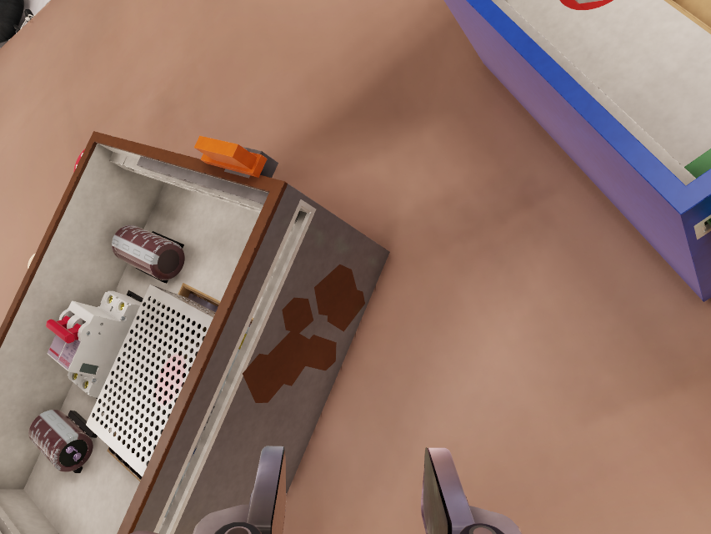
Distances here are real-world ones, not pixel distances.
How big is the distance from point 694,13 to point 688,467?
23.1 cm

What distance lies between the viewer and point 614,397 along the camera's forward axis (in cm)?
31.8

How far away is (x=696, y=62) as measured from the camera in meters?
0.298

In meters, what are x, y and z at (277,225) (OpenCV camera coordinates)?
(-0.044, -0.023, 0.329)

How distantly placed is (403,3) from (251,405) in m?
0.346

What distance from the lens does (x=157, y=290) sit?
420 millimetres

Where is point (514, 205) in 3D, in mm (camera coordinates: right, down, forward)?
(102, -39, 382)

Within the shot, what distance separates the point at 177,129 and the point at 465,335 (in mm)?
396

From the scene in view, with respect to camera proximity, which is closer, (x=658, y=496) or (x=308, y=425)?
(x=658, y=496)

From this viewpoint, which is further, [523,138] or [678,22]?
[523,138]

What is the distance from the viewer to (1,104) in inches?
34.80

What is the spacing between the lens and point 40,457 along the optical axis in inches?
19.09

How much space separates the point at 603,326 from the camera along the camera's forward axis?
0.332 meters

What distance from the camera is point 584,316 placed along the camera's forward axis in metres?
0.339

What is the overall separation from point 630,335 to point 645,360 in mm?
15

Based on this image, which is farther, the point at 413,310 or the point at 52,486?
the point at 52,486

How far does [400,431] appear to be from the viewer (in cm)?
37.7
